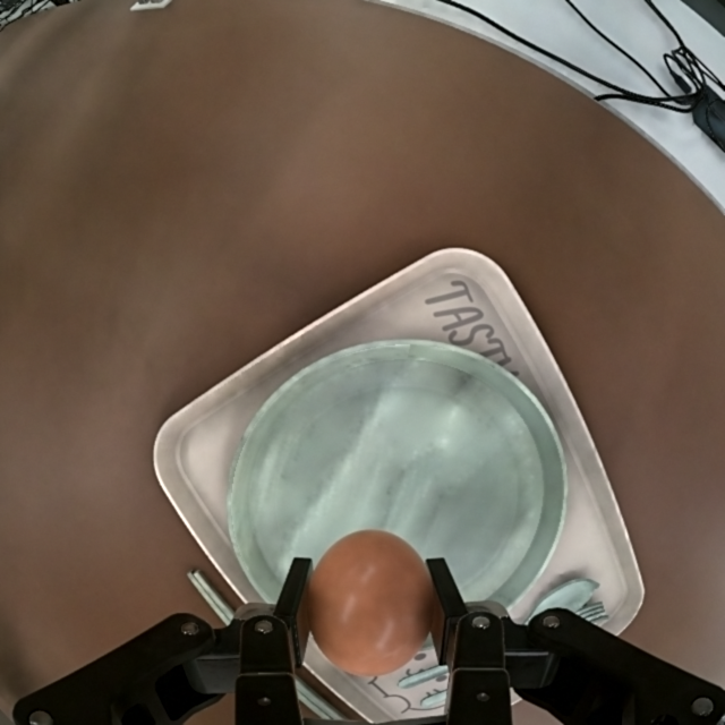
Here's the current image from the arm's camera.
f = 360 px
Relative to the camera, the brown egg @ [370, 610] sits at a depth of 8.4 centimeters.
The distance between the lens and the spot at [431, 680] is 18.5 centimeters.
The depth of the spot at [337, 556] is 9.7 centimeters.
